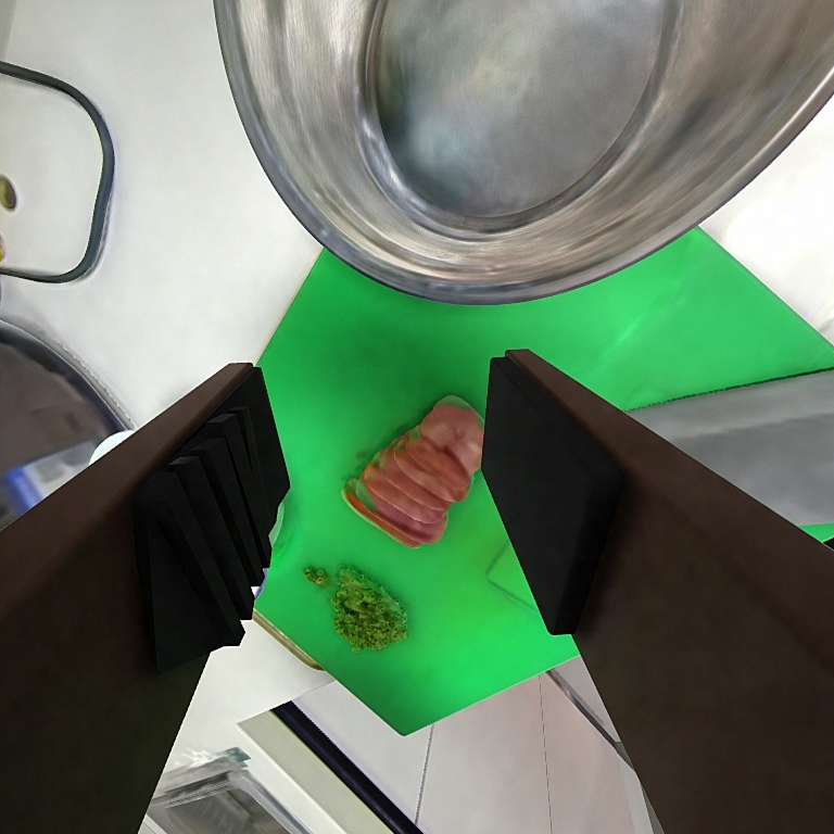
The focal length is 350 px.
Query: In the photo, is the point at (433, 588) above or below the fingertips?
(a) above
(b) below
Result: (b) below
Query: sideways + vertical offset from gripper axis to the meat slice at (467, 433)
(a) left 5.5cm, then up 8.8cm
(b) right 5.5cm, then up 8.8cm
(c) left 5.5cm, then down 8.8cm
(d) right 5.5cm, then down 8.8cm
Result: (d) right 5.5cm, then down 8.8cm
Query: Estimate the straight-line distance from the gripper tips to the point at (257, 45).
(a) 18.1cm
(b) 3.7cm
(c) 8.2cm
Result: (a) 18.1cm
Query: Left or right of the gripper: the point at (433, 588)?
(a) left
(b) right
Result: (b) right
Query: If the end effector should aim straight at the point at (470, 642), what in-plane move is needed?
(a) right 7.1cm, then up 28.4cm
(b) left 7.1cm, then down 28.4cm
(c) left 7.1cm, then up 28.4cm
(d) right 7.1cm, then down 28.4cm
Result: (d) right 7.1cm, then down 28.4cm
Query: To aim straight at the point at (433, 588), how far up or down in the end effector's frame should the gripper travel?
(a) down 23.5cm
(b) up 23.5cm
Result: (a) down 23.5cm
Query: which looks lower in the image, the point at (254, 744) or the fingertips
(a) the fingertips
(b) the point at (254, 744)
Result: (b) the point at (254, 744)
